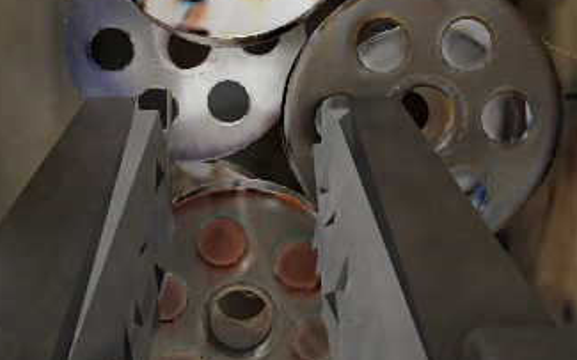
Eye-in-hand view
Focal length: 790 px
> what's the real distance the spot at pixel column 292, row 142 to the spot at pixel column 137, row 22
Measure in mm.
I'd say 23mm.
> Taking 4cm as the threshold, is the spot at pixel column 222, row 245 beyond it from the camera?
Yes.
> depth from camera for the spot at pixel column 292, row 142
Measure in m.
About 0.075m from the camera.
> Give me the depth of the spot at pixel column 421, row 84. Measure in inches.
Estimated at 2.9in.
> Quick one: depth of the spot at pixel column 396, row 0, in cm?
7.4cm from the camera.
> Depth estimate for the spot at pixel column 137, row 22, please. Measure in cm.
About 8.4cm.
